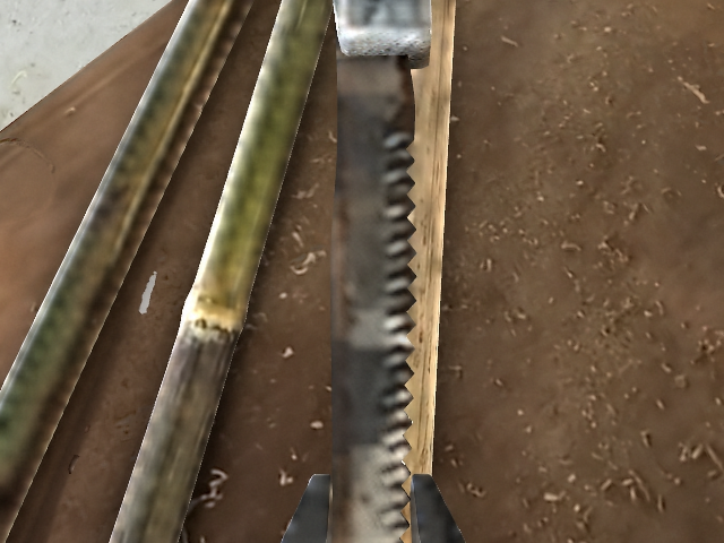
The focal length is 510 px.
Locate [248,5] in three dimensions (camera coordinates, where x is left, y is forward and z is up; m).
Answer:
(0.068, 0.308, 0.160)

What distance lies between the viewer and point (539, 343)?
0.815 feet

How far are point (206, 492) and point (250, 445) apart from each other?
29mm

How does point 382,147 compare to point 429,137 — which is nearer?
point 382,147

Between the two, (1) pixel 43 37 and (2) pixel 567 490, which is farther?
(1) pixel 43 37

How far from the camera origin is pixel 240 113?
0.991ft

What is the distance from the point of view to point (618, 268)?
25.6cm

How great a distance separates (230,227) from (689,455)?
23.6 centimetres

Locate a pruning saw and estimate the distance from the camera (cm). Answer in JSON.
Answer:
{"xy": [358, 217], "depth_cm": 11.9}

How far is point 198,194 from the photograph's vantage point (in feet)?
0.945

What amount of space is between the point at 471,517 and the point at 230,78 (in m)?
0.273

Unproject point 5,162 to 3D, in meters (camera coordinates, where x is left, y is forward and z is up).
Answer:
(0.212, 0.305, 0.065)

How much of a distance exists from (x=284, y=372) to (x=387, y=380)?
0.149m

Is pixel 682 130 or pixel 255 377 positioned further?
pixel 682 130

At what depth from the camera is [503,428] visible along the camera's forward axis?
9.37 inches

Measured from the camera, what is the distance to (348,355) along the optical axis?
11.6 cm

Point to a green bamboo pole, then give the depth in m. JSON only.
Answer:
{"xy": [175, 403], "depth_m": 0.228}

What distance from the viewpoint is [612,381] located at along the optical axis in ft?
0.789

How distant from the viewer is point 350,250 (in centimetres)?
11.8
